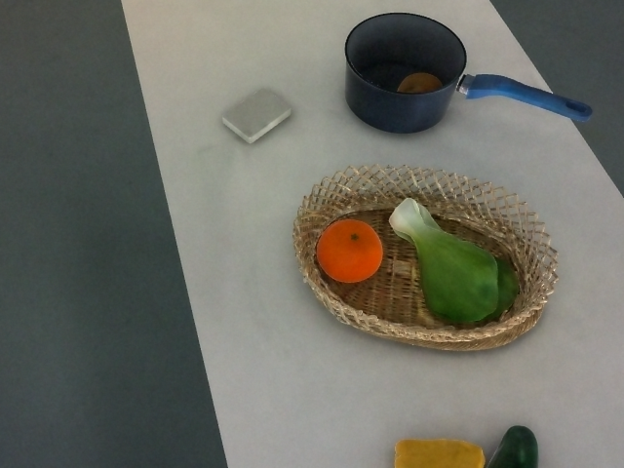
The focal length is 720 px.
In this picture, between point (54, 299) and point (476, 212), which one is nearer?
point (476, 212)

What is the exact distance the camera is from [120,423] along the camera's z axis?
154.4 centimetres

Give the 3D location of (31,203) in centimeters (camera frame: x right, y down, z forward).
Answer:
(-72.6, -8.0, 187.3)

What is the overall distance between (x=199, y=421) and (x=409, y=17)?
95.4 centimetres

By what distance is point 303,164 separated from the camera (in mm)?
1001

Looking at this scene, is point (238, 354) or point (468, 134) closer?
point (238, 354)

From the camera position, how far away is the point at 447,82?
1.084 metres

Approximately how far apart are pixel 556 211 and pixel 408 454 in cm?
42.5

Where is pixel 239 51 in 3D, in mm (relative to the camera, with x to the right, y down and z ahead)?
(-114, -286, 1131)

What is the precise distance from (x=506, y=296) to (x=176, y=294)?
1.037 m

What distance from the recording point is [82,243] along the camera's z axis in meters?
1.808

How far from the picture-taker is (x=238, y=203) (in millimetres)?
956

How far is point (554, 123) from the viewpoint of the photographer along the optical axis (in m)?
1.068

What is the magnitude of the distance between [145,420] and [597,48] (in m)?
1.798

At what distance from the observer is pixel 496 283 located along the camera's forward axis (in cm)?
84.1

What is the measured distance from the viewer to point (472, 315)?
826 mm

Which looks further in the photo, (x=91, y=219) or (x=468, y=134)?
(x=91, y=219)
